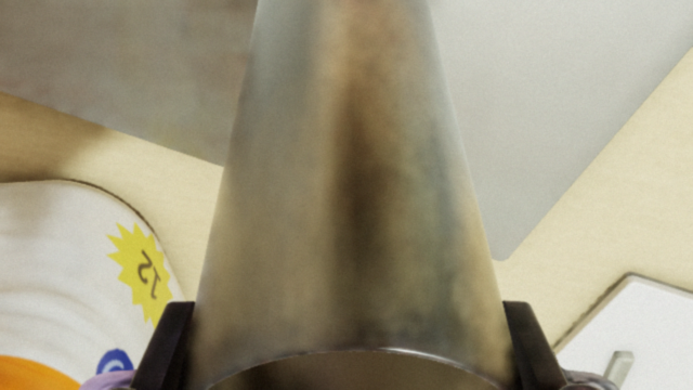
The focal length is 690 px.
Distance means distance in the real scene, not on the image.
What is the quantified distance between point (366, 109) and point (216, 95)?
20.3 cm

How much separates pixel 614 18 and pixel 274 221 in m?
0.250

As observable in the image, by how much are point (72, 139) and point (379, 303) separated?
0.335 metres

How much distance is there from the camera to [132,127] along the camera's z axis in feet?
1.256

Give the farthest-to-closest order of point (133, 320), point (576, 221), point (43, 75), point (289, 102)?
point (576, 221)
point (133, 320)
point (43, 75)
point (289, 102)

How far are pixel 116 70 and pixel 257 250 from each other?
24.3 centimetres

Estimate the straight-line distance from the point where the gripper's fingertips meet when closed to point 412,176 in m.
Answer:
0.044

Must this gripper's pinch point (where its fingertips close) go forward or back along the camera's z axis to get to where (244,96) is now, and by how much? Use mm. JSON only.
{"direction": "forward", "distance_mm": 29}

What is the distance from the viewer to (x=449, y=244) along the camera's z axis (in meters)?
0.155

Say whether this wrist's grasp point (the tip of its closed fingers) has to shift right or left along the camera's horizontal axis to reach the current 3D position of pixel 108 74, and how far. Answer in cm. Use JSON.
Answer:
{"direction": "left", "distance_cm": 12.5}

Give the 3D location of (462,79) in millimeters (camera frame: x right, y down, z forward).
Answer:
(61, -60, 359)

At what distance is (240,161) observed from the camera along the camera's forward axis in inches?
7.28

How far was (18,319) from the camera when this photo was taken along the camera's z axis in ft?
1.155

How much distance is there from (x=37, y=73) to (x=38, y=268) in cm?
10.6

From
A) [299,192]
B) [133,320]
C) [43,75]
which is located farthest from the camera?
[133,320]

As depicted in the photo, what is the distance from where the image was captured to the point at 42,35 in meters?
0.346

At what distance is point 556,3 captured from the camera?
33.1 centimetres

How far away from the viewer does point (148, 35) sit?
0.345m

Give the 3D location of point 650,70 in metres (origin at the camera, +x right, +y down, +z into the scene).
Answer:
(0.156, -0.064, 0.354)

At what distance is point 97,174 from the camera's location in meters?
0.435

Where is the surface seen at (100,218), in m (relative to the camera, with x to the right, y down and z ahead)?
(-0.150, 0.014, 0.419)

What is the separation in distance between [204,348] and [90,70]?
259mm

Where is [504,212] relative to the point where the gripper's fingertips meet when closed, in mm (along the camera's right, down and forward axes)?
(95, -20, 232)

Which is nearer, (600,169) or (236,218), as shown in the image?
(236,218)

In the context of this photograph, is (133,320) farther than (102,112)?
Yes

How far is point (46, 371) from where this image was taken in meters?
0.340

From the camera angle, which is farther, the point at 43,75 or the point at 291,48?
the point at 43,75
